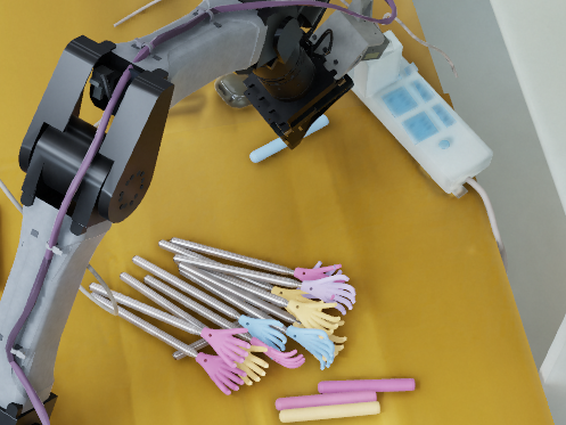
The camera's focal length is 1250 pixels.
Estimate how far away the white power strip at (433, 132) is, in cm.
150.0
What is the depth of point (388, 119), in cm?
145.2
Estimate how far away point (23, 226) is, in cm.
104.3
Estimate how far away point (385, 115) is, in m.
1.455
